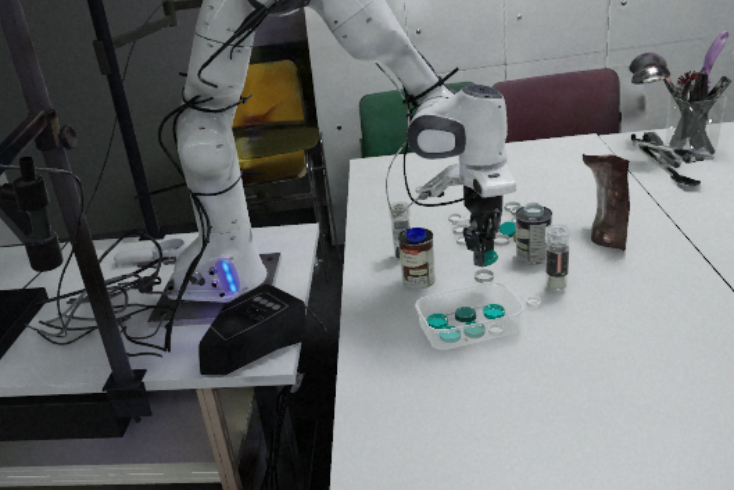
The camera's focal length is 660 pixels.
I'd like to know which is nearer the camera: the clear plastic container near x=443, y=336 or the brown pouch near x=608, y=211.
Answer: clear plastic container
Quick question, how long is the clear plastic container near x=443, y=336, in m? Number only.
Answer: 0.19
what is distance between the tin can near x=415, y=263 and the brown pouch near x=608, y=211
Use m. Number only.
Answer: 0.43
